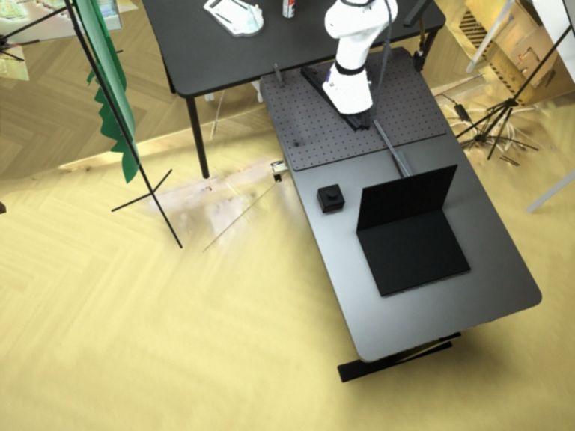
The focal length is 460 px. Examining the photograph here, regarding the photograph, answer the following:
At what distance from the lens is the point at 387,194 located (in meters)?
1.524

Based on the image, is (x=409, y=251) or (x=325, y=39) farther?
(x=325, y=39)

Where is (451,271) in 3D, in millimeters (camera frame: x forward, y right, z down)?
(1594, 571, 196)

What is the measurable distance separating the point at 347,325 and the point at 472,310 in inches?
17.05

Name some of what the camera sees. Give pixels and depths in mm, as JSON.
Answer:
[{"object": "plate", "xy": [236, 23], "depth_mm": 2023}, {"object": "laptop", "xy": [413, 205], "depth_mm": 1620}, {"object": "push button box", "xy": [326, 197], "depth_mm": 1642}]

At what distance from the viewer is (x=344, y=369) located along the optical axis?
2.098 meters

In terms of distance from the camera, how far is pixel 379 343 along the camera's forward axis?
4.920 feet

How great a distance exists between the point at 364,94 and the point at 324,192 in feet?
1.408

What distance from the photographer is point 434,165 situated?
70.44 inches

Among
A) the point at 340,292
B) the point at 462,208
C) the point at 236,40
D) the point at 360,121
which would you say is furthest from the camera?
the point at 236,40

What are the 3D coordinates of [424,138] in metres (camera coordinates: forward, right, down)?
(1.829, 0.548, -0.306)

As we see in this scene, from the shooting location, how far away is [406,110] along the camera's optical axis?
73.91 inches

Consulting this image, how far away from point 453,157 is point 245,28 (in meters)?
1.044

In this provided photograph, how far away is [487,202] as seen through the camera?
68.27 inches

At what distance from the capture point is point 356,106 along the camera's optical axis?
1.794m

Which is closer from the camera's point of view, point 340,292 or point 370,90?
point 340,292

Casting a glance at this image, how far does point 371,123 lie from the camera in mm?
1841

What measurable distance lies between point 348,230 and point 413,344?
0.446 metres
